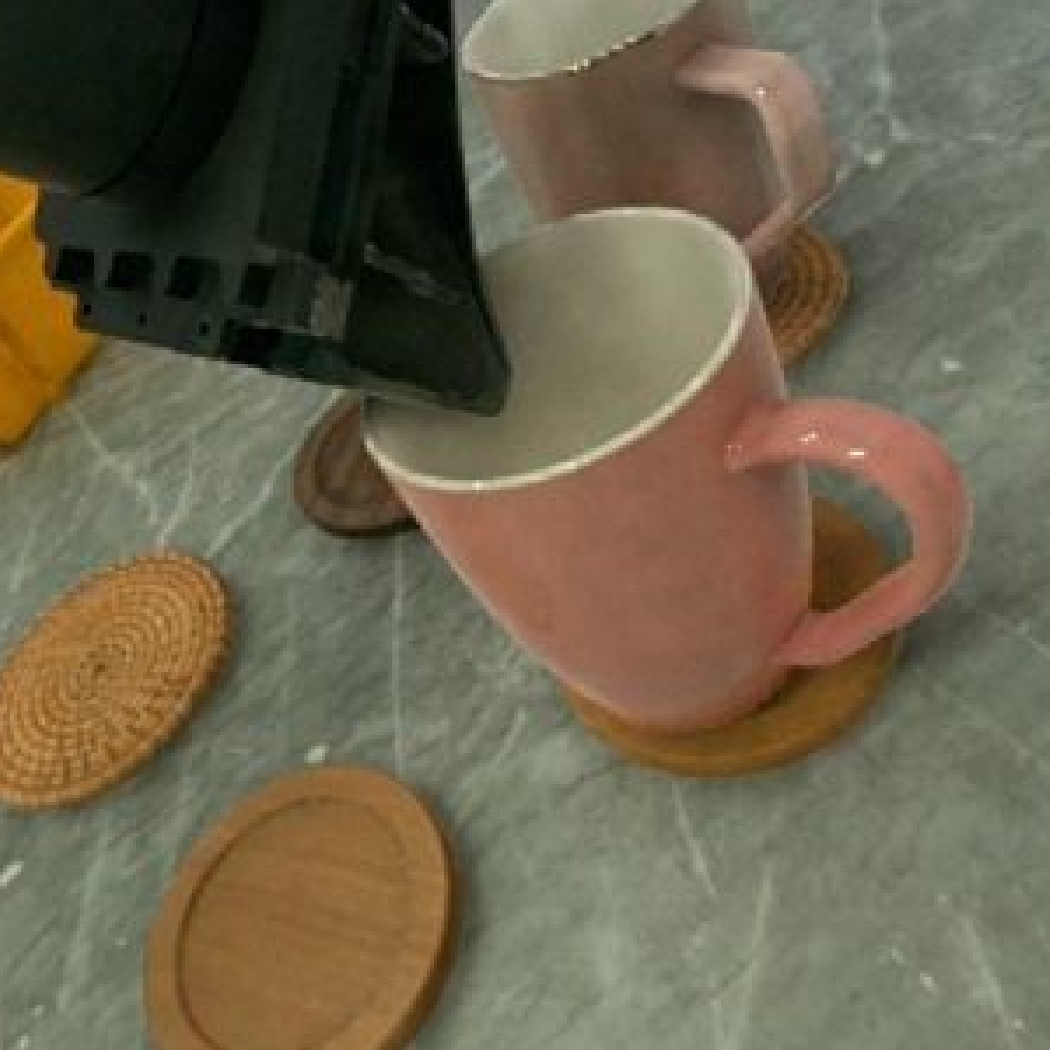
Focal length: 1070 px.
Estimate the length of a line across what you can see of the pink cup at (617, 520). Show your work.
Physical size ≈ 7.9 cm
Edge pixels: (507, 633), (776, 359)
Size in the image = √((776 − 507)² + (633 − 359)²) = 384 px
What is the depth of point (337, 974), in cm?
26.4
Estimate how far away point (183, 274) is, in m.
0.177
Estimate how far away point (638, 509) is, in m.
0.192
